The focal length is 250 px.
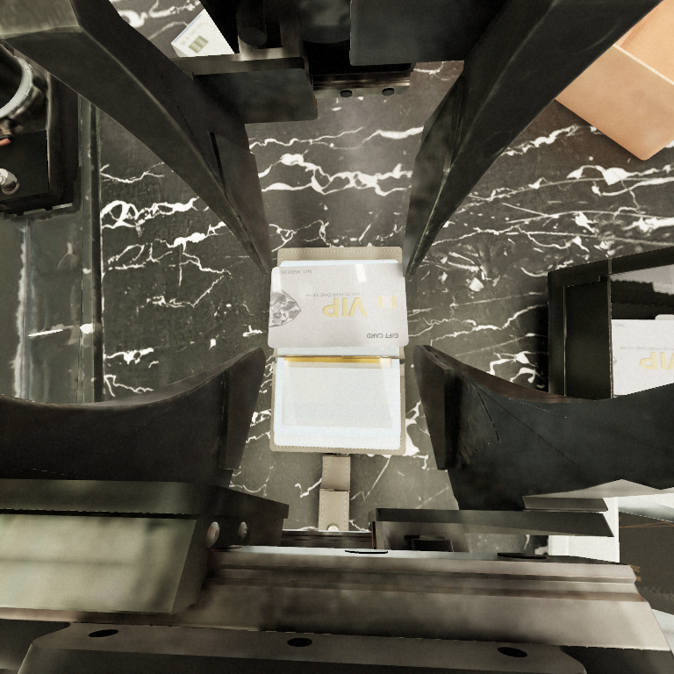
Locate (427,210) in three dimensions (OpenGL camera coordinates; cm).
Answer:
(4.0, 5.6, -11.3)

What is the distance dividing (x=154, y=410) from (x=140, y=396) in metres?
0.014

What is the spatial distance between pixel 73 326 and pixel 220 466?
231mm

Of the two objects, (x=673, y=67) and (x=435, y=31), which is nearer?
(x=435, y=31)

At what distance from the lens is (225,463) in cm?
11.0

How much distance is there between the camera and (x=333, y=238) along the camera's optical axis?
0.220 m

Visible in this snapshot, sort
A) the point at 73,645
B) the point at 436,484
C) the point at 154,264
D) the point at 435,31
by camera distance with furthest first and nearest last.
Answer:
the point at 154,264 → the point at 436,484 → the point at 435,31 → the point at 73,645

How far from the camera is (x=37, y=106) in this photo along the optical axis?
22.5cm

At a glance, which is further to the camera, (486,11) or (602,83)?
(602,83)

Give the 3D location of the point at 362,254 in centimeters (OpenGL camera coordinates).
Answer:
(2.2, 6.9, -21.3)

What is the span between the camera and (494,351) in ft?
0.655

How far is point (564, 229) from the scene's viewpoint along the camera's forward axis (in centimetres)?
20.8

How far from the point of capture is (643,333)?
182 millimetres

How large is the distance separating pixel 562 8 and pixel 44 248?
0.374 m

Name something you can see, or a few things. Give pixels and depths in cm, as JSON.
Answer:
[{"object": "gold card", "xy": [333, 360], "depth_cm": 20.0}, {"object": "grey card holder", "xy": [304, 421], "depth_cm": 19.4}, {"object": "silver card", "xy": [343, 312], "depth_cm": 15.8}]

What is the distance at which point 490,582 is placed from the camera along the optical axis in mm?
29

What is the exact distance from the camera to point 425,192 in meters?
0.118

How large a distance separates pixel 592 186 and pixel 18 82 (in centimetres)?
48.7
